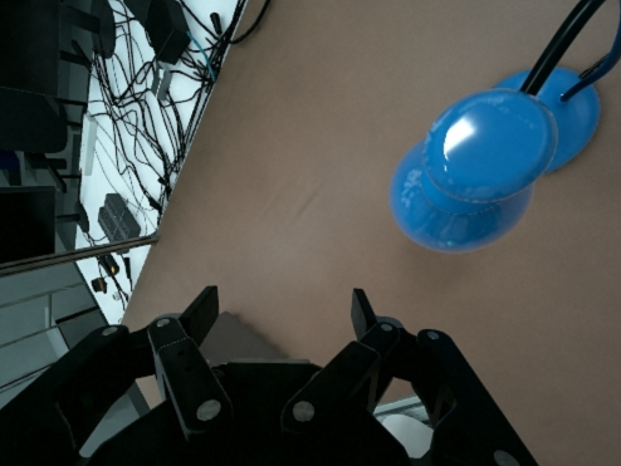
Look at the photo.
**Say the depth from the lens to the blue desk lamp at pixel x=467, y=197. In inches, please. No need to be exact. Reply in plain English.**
The camera is separated from the blue desk lamp at pixel x=467, y=197 by 4 inches.

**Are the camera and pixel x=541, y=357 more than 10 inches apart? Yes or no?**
Yes.

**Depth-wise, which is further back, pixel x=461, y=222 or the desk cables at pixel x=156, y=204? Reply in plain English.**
In terms of distance to the camera, between pixel x=461, y=222 and the desk cables at pixel x=156, y=204 the larger belongs to the desk cables at pixel x=156, y=204.

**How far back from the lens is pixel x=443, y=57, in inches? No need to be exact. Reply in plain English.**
Pixel x=443, y=57 is at a depth of 15 inches.

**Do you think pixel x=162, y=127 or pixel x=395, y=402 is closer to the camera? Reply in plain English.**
Comparing how far pixel x=162, y=127 and pixel x=395, y=402 are from the camera, the nearer is pixel x=395, y=402.

